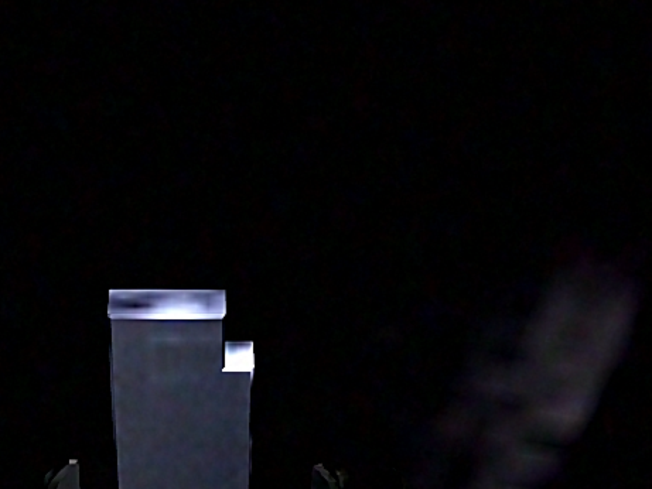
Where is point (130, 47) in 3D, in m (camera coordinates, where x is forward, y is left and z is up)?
(0.190, 0.023, 0.023)

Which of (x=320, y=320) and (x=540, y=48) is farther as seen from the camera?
(x=320, y=320)

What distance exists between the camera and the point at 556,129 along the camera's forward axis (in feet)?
0.655

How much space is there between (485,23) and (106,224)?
2.10 inches

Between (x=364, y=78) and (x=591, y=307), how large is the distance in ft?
0.153

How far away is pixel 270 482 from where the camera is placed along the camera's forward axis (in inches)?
9.06

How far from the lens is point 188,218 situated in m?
0.204

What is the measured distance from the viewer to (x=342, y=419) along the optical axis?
0.224 meters

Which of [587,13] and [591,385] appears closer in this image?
[587,13]

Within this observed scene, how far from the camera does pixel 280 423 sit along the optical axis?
0.224 metres

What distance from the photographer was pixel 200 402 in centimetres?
21.3

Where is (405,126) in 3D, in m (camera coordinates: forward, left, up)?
(0.198, -0.010, 0.014)

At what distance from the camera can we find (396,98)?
196mm

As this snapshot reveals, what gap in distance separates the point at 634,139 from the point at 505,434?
1.93 inches

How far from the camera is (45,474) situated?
18.3cm

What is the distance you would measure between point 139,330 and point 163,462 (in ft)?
0.075
